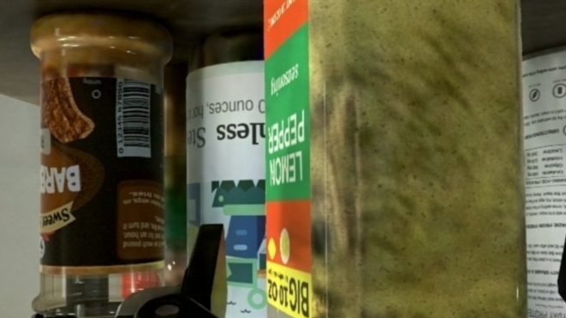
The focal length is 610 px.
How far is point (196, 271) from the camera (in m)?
0.129
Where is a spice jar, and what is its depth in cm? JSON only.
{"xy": [92, 231], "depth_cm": 22.7}
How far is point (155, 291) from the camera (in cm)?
12.6
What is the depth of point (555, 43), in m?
0.287
